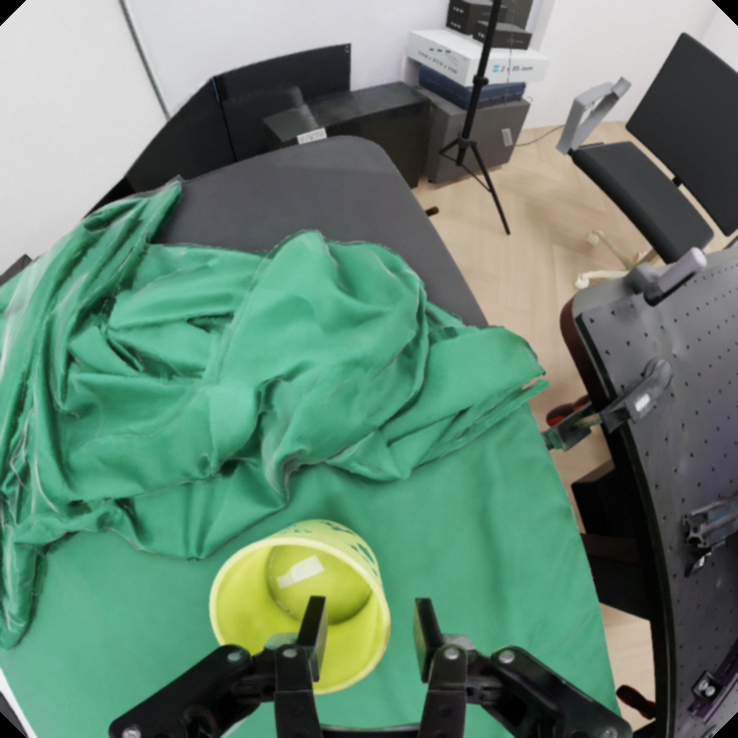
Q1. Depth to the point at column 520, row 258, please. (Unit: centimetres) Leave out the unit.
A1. 119.5

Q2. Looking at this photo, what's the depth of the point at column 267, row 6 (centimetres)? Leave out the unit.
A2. 57.3

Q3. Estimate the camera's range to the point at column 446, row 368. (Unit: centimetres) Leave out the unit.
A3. 23.1

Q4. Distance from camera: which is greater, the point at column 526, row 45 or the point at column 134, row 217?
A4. point at column 526, row 45

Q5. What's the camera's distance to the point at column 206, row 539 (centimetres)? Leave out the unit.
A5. 21.3

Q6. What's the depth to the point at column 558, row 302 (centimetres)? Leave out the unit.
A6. 113.9

